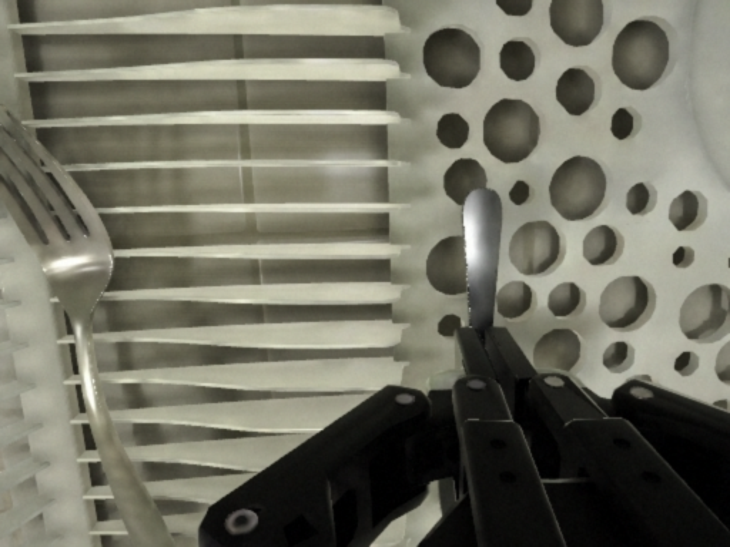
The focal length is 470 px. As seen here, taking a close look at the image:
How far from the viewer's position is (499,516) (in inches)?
2.81

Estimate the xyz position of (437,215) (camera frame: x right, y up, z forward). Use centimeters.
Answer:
(2.6, 2.1, 17.4)

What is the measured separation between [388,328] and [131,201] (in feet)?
0.35

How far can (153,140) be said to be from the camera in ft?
0.57

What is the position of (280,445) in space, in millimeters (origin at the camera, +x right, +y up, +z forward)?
(-33, -67, 186)

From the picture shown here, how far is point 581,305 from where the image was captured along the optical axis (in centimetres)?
19.0

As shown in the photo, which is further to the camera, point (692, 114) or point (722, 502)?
point (692, 114)

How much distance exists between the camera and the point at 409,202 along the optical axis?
17.2cm

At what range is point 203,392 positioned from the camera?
19.6 centimetres

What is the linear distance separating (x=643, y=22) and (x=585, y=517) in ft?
0.60

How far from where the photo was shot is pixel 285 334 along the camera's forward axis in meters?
0.17

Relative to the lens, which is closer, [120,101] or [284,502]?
[284,502]

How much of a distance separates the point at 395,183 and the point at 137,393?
13.4 cm

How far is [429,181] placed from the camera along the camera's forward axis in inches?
6.75

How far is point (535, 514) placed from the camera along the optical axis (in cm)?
7.1

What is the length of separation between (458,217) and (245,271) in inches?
3.34

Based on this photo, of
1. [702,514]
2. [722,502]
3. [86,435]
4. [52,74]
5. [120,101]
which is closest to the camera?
[702,514]
